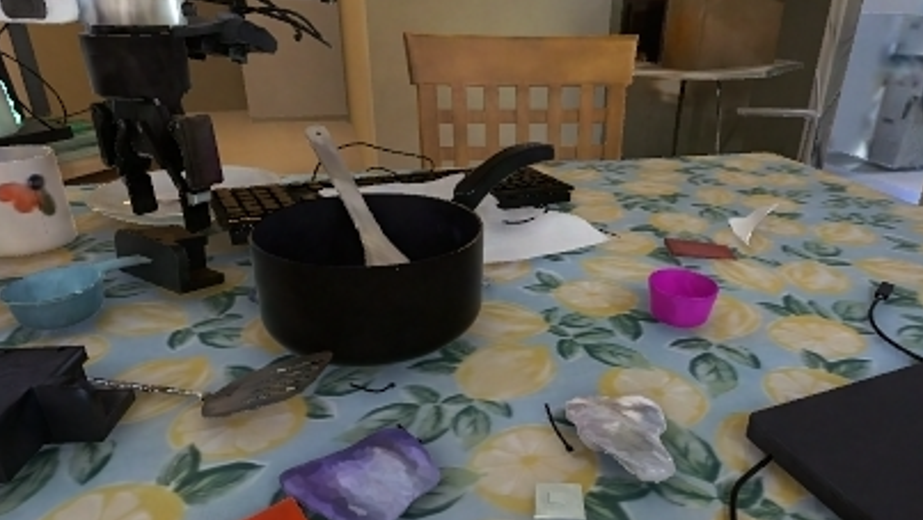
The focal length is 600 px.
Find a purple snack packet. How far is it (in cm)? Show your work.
Location: (342, 482)
Edge pixels: (312, 510), (432, 459)
Size in pixels = √((432 - 312)² + (510 - 459)²) = 130 px
Real size ≈ 6.9 cm
Distance from the camera = focal length · real size / size in pixels = 600 · 6.9 / 130 = 31.8 cm
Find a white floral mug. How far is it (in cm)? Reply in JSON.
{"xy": [12, 211], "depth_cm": 60.7}
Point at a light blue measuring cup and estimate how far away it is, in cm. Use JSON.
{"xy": [56, 292], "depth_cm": 52.4}
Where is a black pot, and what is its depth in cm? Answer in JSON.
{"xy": [317, 282], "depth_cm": 41.0}
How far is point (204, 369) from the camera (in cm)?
44.6
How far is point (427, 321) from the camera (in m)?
0.441
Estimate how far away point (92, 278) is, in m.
0.526
